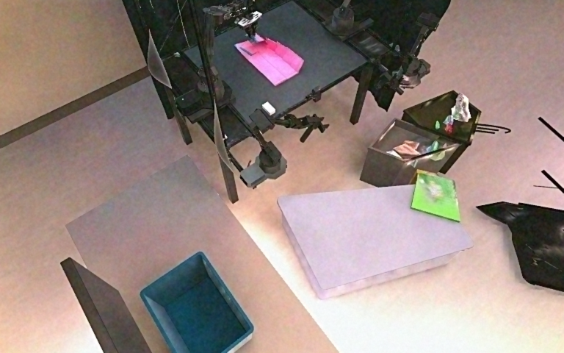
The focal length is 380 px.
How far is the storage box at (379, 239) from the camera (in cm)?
224.0
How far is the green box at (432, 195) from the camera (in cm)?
215.3
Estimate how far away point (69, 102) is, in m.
2.91
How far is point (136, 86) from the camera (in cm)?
313.2
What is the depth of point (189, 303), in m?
1.56
